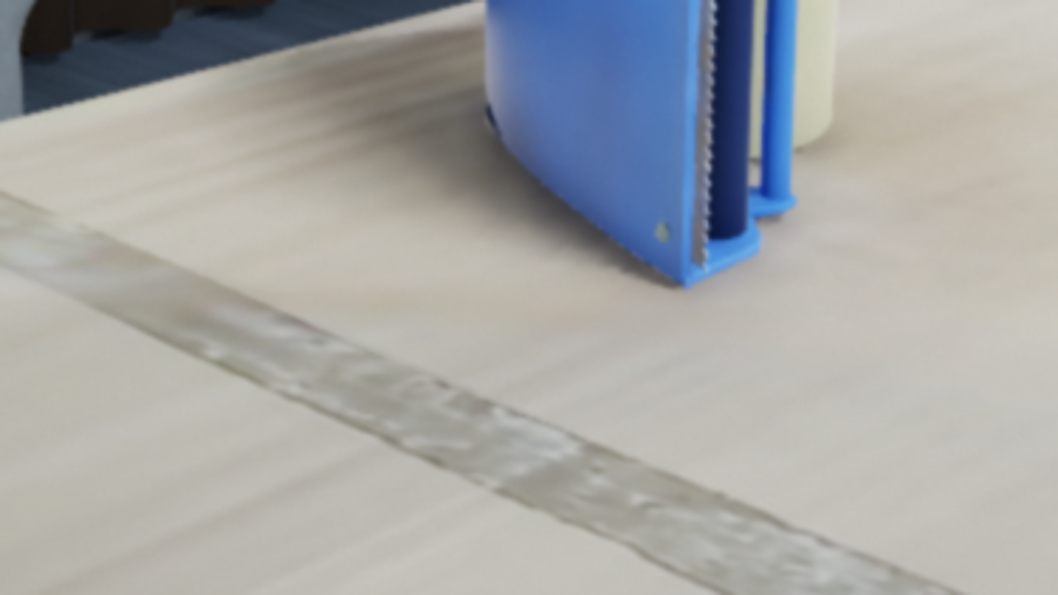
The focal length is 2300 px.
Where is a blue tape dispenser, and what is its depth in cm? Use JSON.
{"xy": [718, 60], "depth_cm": 48.7}
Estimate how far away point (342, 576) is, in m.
0.36
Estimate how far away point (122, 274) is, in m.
0.48
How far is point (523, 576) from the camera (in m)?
0.36
